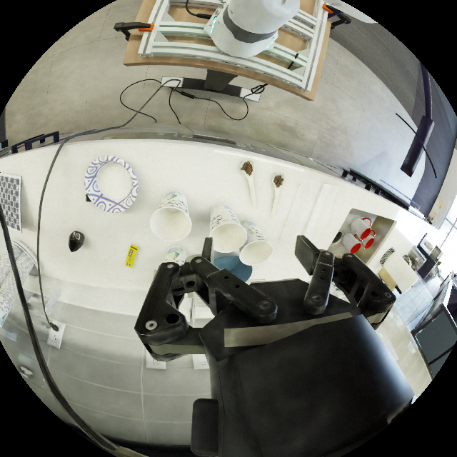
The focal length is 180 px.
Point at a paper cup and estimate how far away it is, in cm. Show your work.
Pixel: (230, 240)
Edge pixels: (216, 204), (234, 251)
Apparent size = sqrt((234 - 216)^2 + (251 - 204)^2) = 50 px
Real size: about 13.1 cm
Distance from the camera = focal length * real size / apparent size = 180 * 13.1 / 50 = 47.2 cm
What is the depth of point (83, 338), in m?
0.404
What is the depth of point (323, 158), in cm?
133.0
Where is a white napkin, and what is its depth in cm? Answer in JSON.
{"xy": [308, 203], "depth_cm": 51.5}
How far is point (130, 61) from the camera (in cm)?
27.6
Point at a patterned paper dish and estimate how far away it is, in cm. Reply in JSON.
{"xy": [117, 189], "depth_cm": 38.4}
